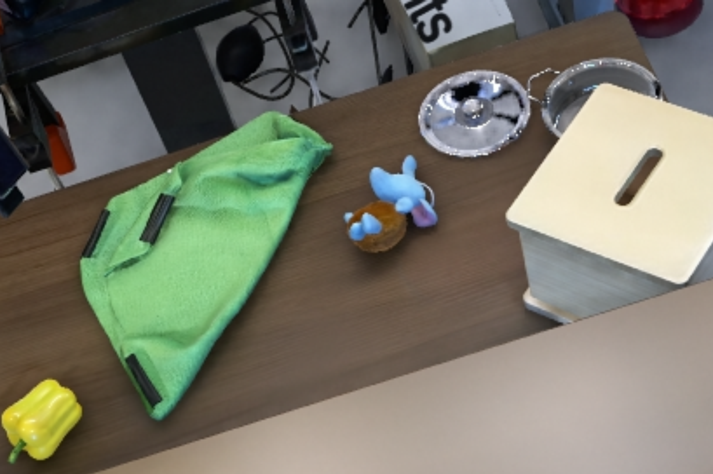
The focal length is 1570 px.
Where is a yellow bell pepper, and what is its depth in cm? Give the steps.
Location: (40, 434)
Edges: (13, 444), (74, 396)
Apparent size = √((74 − 13)² + (444 − 396)²) = 78 px
Actual size ≈ 6.3 cm
Distance from the camera = focal length × actual size / apparent size = 1570 × 6.3 / 78 = 126.8 cm
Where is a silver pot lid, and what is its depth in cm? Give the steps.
Location: (466, 129)
Edges: (418, 115), (529, 115)
Apparent size = 529 − 418 = 111 px
Actual size ≈ 9.8 cm
Distance from the camera = focal length × actual size / apparent size = 1570 × 9.8 / 111 = 138.6 cm
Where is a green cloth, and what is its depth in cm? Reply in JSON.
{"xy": [224, 204], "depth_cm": 135.1}
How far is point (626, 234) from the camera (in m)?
1.128
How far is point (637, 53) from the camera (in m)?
1.366
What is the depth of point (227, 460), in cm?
107.6
